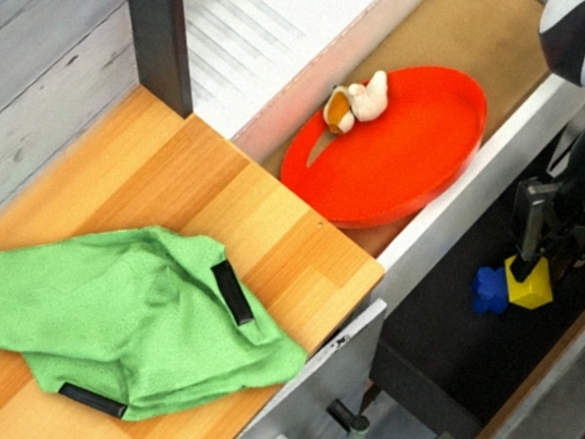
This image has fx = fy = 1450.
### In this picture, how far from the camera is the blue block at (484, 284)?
144.5 centimeters, roughly.

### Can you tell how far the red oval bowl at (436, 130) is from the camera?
The camera is 120.1 centimeters from the red oval bowl at (436, 130).

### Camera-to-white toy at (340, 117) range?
Close to 123.6 centimeters.

